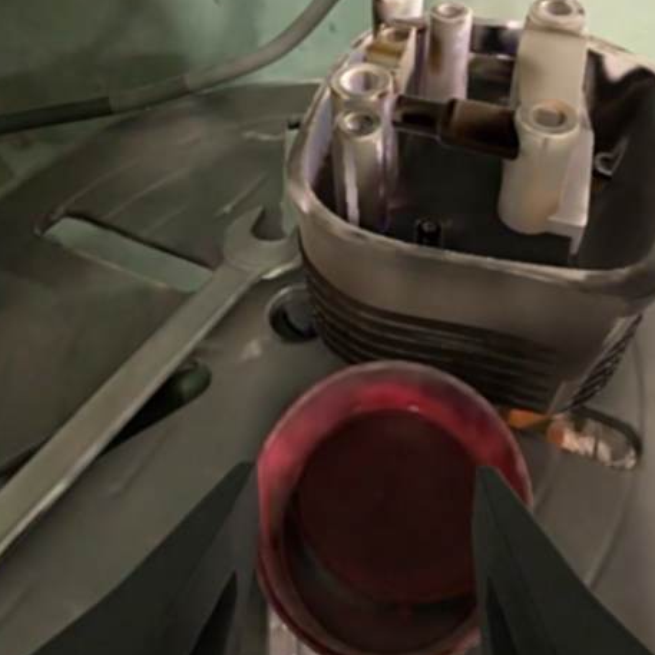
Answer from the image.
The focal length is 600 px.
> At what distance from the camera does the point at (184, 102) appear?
11.0 in
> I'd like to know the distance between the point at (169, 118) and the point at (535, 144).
7.7 in
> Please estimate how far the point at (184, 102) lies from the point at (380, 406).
7.3 in
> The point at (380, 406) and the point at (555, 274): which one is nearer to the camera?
the point at (555, 274)
